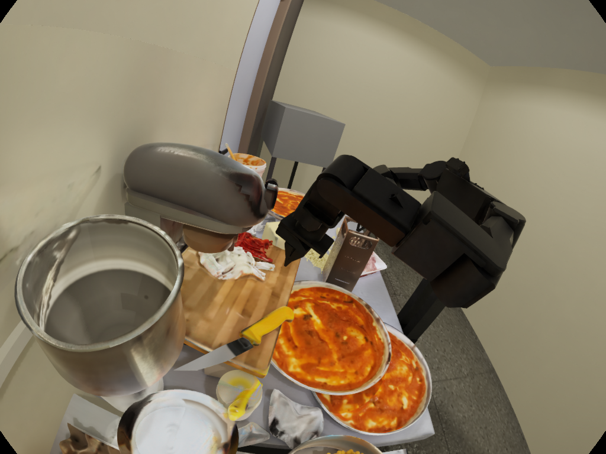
[request] Give me the depth of the small pale tub located at (231, 385).
[reply] 13.4 inches
[request] What margin of depth does the grey stand mixer located at (176, 190) have over point (466, 279)?
[reply] 2.0 inches
[request] Is point (444, 200) more than 8 inches from where the picture was taken? Answer yes or no.
[reply] Yes
[request] What is the direct line distance between the yellow handled knife located at (237, 345) and the crumpled whitish bag located at (287, 428)?
[reply] 7.0 inches
[request] depth from camera for the steel mixer bowl located at (114, 297)
[reply] 11.8 inches
